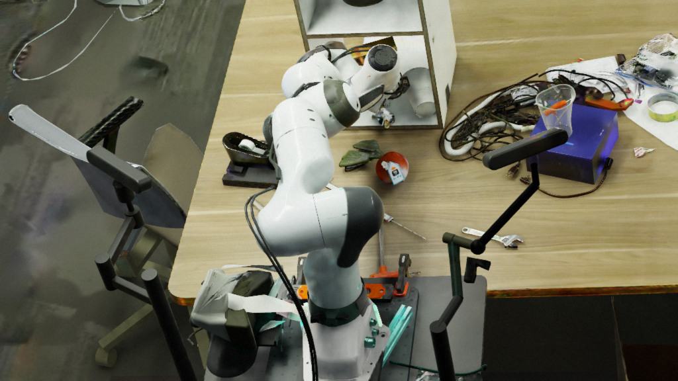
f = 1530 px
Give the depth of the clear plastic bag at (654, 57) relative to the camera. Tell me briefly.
386 cm, roughly.

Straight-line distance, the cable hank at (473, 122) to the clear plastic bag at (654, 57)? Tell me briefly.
It comes to 50 cm.

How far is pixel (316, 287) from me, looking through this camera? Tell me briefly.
I'd say 304 cm.

